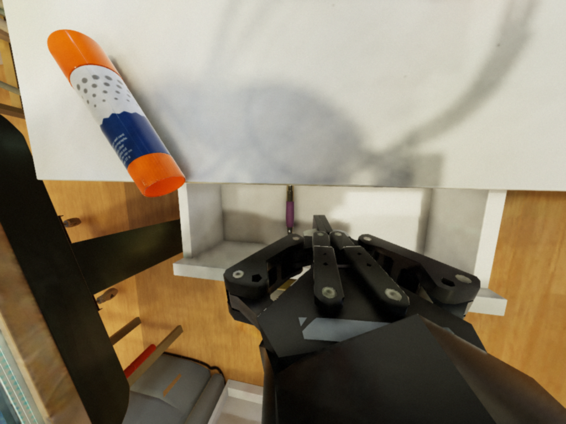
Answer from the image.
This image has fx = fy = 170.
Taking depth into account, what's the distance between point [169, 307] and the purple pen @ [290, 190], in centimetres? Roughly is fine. approximately 132 centimetres
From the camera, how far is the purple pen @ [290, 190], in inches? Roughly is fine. approximately 10 inches
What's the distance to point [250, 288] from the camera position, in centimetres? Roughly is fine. approximately 8 centimetres
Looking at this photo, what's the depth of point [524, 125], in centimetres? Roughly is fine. approximately 8 centimetres
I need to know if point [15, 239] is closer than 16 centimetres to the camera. no
